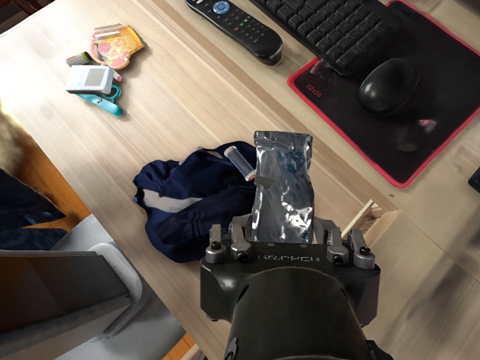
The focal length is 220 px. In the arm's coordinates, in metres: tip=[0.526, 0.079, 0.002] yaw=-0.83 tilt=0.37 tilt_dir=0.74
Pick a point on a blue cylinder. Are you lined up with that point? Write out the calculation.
Blue cylinder: pixel (231, 155)
Where the gripper would land: (278, 219)
Gap right in the picture ≈ -0.073 m
Gap up in the picture ≈ 0.091 m
Picture right, in the arm's axes = (cos(yaw), sin(yaw)) = (cos(-0.83), sin(-0.83)) = (0.675, -0.738)
Picture up, in the arm's axes = (-sin(yaw), cos(yaw)) = (0.738, 0.675)
Move = gap right * picture right + gap up * picture up = -0.073 * (0.675, -0.738) + 0.091 * (0.738, 0.675) = (0.018, 0.115) m
New position = tip + move = (0.526, 0.079) + (0.018, 0.115) = (0.544, 0.194) m
Distance to move = sqrt(0.018^2 + 0.115^2) = 0.116 m
Lined up (within 0.02 m)? 0.116 >= 0.02, so no
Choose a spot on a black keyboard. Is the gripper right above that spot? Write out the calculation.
Black keyboard: pixel (320, 11)
Where the gripper would land: (278, 219)
Gap right in the picture ≈ 0.052 m
Gap up in the picture ≈ 0.290 m
Picture right, in the arm's axes = (cos(yaw), sin(yaw)) = (cos(-0.83), sin(-0.83)) = (0.675, -0.738)
Picture up, in the arm's axes = (-sin(yaw), cos(yaw)) = (0.738, 0.675)
Move = gap right * picture right + gap up * picture up = 0.052 * (0.675, -0.738) + 0.290 * (0.738, 0.675) = (0.249, 0.157) m
New position = tip + move = (0.526, 0.079) + (0.249, 0.157) = (0.775, 0.236) m
Distance to move = sqrt(0.249^2 + 0.157^2) = 0.294 m
Lined up (within 0.02 m)? 0.294 >= 0.02, so no
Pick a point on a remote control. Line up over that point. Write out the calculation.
Remote control: pixel (253, 40)
Where the gripper would land: (278, 219)
Gap right in the picture ≈ -0.042 m
Gap up in the picture ≈ 0.238 m
Picture right, in the arm's axes = (cos(yaw), sin(yaw)) = (cos(-0.83), sin(-0.83)) = (0.675, -0.738)
Picture up, in the arm's axes = (-sin(yaw), cos(yaw)) = (0.738, 0.675)
Move = gap right * picture right + gap up * picture up = -0.042 * (0.675, -0.738) + 0.238 * (0.738, 0.675) = (0.147, 0.192) m
New position = tip + move = (0.526, 0.079) + (0.147, 0.192) = (0.673, 0.271) m
Distance to move = sqrt(0.147^2 + 0.192^2) = 0.242 m
Lined up already (within 0.02 m)? 0.242 >= 0.02, so no
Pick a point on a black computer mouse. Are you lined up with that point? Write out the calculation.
Black computer mouse: pixel (380, 101)
Where the gripper would land: (278, 219)
Gap right in the picture ≈ 0.122 m
Gap up in the picture ≈ 0.143 m
Picture right, in the arm's axes = (cos(yaw), sin(yaw)) = (cos(-0.83), sin(-0.83)) = (0.675, -0.738)
Picture up, in the arm's axes = (-sin(yaw), cos(yaw)) = (0.738, 0.675)
Move = gap right * picture right + gap up * picture up = 0.122 * (0.675, -0.738) + 0.143 * (0.738, 0.675) = (0.188, 0.006) m
New position = tip + move = (0.526, 0.079) + (0.188, 0.006) = (0.714, 0.085) m
Distance to move = sqrt(0.188^2 + 0.006^2) = 0.188 m
Lined up (within 0.02 m)? 0.188 >= 0.02, so no
